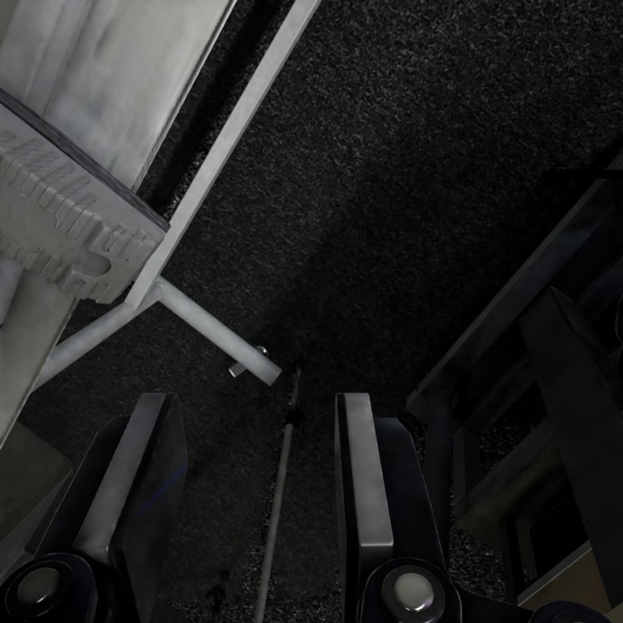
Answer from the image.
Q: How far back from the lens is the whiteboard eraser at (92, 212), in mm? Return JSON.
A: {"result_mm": 304}
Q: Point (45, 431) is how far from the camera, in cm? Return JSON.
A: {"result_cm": 135.0}
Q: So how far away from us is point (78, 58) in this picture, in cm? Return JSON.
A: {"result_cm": 34.0}
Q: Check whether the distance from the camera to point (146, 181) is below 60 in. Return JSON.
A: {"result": true}
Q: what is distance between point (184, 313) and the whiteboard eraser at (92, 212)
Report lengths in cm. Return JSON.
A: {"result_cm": 73.5}
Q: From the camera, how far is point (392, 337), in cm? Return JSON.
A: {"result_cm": 107.1}
